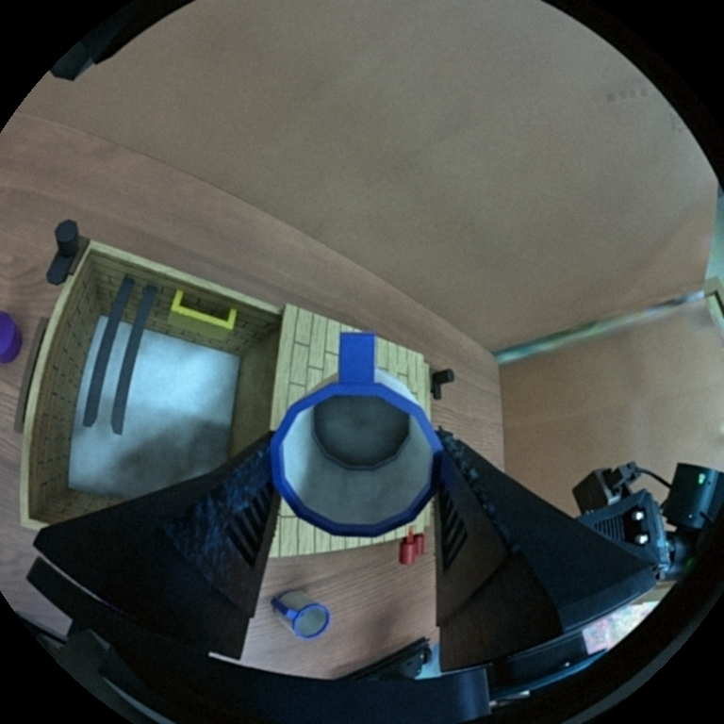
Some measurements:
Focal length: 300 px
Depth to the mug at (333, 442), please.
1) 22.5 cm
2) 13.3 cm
2)
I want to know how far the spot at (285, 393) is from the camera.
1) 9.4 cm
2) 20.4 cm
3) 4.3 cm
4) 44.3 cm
2)
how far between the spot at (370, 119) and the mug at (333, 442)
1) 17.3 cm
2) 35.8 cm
2)
